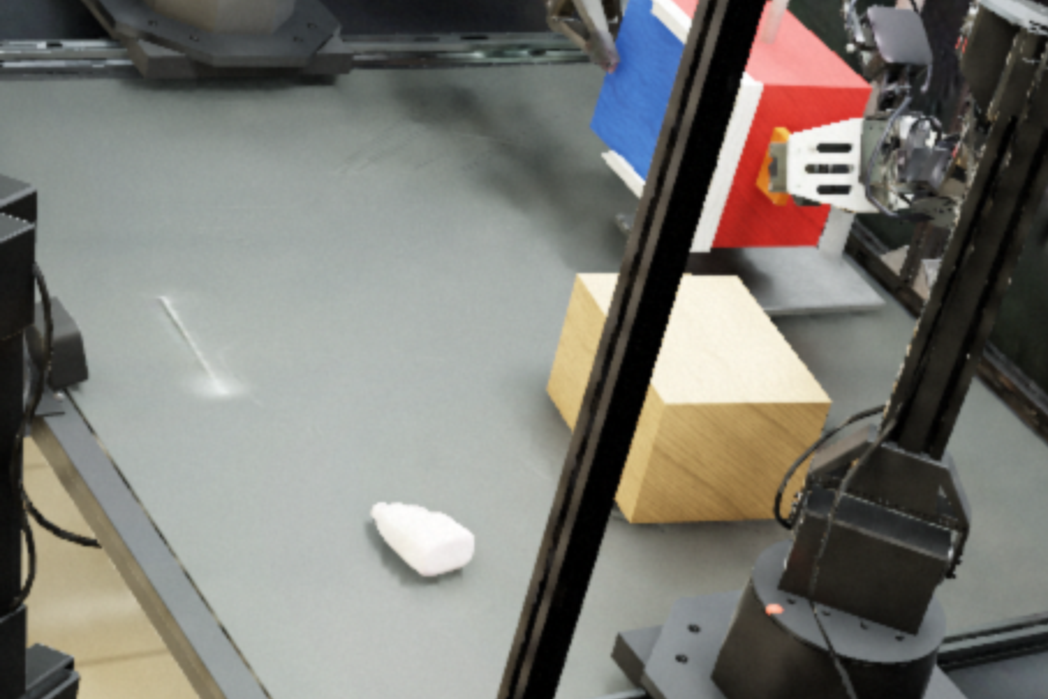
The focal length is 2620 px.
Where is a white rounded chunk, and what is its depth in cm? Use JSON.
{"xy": [443, 545], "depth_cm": 167.3}
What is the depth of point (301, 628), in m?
1.609
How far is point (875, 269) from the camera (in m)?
2.201
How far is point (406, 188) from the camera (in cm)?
210.7
